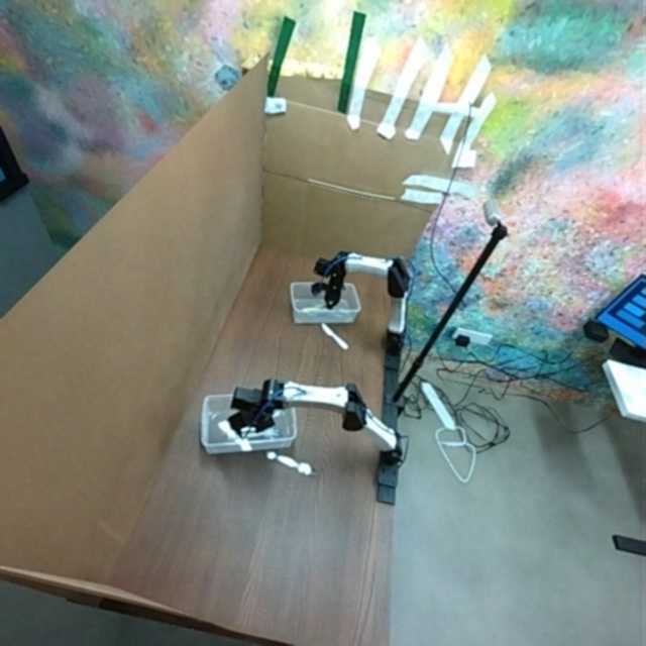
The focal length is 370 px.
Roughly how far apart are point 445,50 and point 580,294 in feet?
4.613

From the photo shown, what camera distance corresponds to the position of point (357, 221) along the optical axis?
1.871 metres

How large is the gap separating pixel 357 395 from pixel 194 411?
65.8 cm

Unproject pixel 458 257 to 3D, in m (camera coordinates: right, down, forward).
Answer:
(0.707, -0.339, 1.951)

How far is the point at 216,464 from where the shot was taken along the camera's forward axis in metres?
1.273

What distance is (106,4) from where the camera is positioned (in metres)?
1.396

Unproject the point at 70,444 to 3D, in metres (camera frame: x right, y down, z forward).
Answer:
(-0.467, 0.224, 0.692)

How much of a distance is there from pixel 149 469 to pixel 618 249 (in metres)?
2.179

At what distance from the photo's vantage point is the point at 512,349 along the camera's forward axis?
93.89 inches

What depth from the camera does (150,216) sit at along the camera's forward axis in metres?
0.799

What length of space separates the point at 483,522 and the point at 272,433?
1.445 metres

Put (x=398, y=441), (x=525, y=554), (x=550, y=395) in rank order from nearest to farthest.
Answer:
1. (x=398, y=441)
2. (x=525, y=554)
3. (x=550, y=395)

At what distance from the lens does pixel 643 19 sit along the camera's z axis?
3.916ft

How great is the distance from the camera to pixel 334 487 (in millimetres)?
1290

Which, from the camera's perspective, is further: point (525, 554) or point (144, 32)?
point (525, 554)

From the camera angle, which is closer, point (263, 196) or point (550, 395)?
point (263, 196)

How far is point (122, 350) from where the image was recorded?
2.652ft

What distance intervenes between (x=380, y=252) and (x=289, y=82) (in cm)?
88.9

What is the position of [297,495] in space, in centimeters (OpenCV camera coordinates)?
(-8.6, 57.6, 125.3)

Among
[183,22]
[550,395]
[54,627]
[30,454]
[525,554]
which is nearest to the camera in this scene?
[30,454]

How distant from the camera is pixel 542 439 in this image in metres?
2.451

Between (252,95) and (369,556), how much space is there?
1595 mm

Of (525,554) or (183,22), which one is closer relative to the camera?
(183,22)
